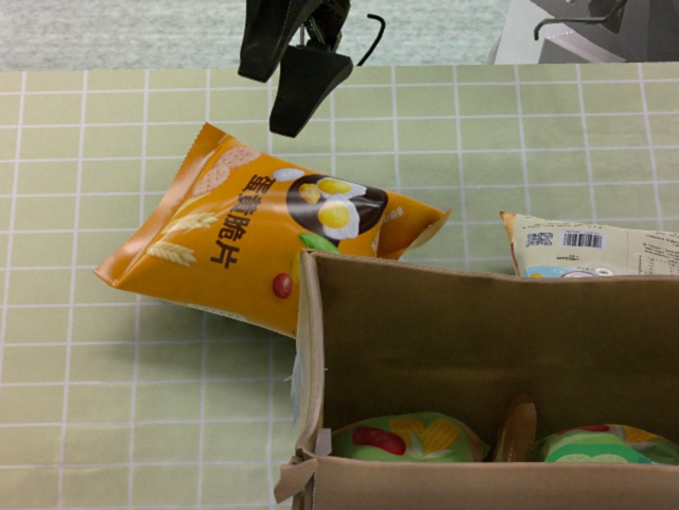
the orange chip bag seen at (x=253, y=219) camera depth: 2.29 m
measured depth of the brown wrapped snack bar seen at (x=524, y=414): 2.15 m
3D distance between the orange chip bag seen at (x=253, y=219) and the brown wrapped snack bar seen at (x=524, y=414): 0.26 m
